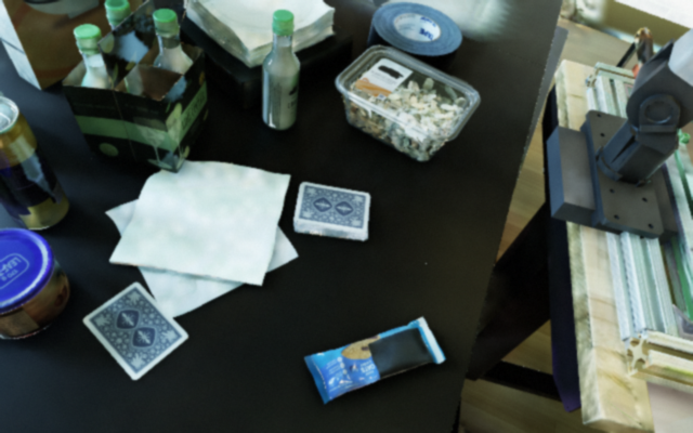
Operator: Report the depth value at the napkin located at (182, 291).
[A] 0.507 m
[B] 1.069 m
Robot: A
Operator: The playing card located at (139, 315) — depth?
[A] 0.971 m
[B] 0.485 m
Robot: B
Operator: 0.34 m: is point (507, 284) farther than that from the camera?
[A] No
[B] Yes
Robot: B
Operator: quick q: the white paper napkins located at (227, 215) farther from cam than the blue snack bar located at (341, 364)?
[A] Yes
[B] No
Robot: A
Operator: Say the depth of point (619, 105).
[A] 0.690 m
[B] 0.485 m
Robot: A
